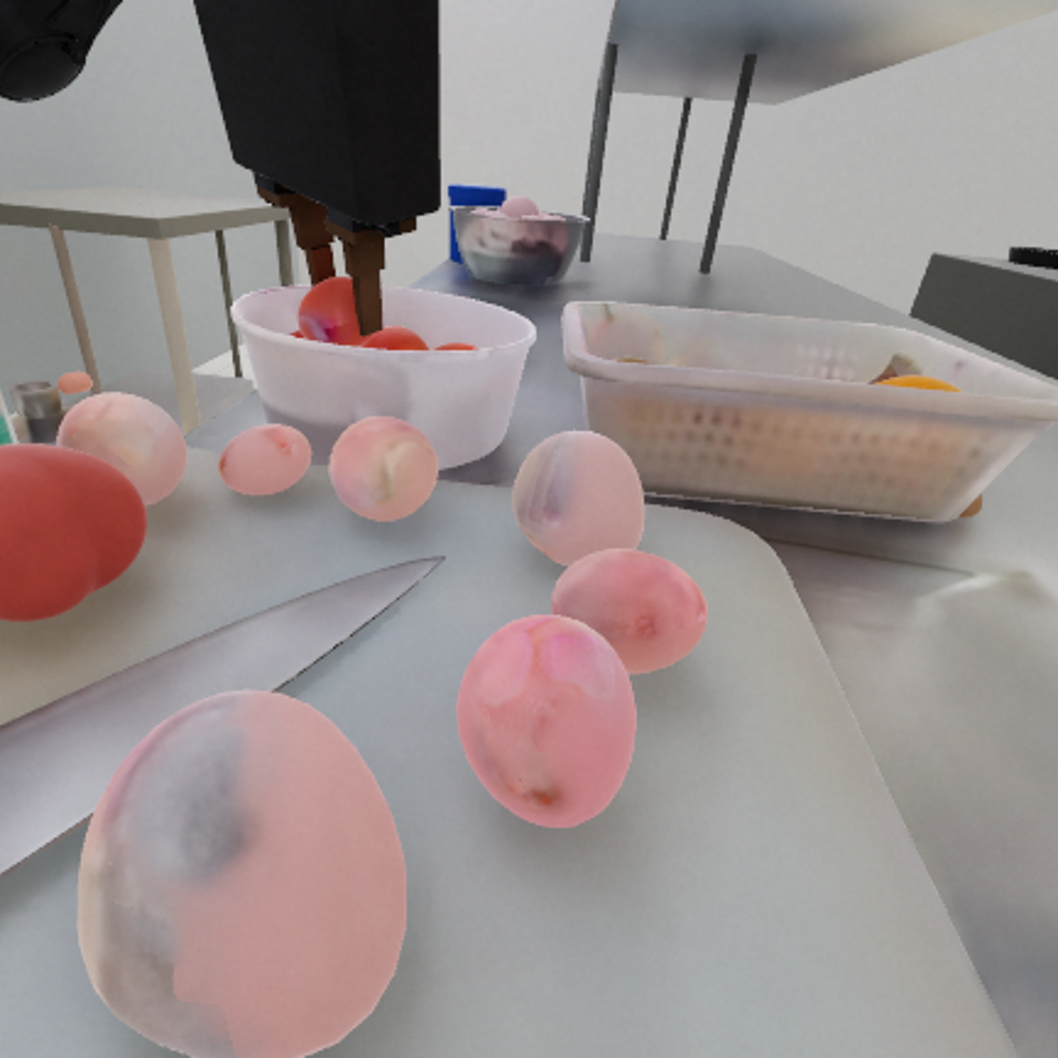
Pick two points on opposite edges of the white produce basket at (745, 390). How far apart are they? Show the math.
Real span ≈ 23.5 cm
Edges: (583, 393), (1037, 436)
Apparent span = √((1037 - 583)² + (436 - 393)²) = 456 px
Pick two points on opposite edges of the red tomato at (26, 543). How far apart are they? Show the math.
Real span ≈ 5.3 cm
Edges: (26, 443), (26, 621)
Apparent span = 621 - 443 = 178 px
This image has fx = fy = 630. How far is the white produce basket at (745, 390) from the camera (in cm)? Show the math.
Depth = focal length · real span / apparent span = 630 · 23.5 / 456 = 32.5 cm
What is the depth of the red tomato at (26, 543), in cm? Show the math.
Depth = focal length · real span / apparent span = 630 · 5.3 / 178 = 18.8 cm
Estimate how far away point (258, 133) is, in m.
0.314
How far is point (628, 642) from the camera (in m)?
0.175
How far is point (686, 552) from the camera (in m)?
0.268
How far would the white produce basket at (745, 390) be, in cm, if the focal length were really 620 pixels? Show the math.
Depth = focal length · real span / apparent span = 620 · 23.5 / 456 = 32.0 cm
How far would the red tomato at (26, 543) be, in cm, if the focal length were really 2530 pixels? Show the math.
Depth = focal length · real span / apparent span = 2530 · 5.3 / 178 = 75.3 cm
